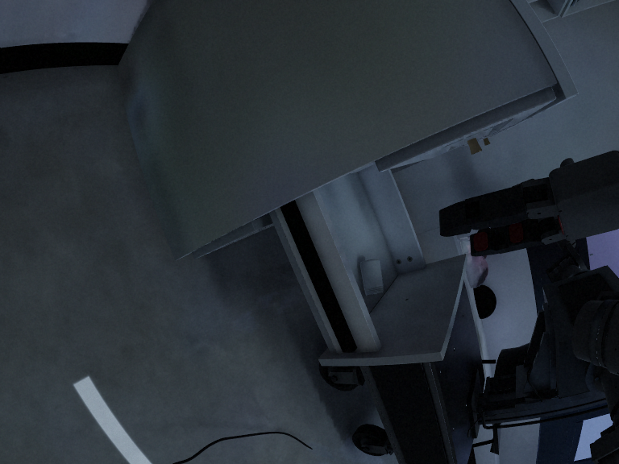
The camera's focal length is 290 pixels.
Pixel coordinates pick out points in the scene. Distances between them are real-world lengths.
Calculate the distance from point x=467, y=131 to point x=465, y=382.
76.0 centimeters
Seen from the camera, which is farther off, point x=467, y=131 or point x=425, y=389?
Point x=425, y=389
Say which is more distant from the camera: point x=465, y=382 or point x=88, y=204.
Point x=465, y=382
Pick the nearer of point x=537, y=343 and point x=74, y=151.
Point x=74, y=151
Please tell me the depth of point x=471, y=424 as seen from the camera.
66.2 centimeters
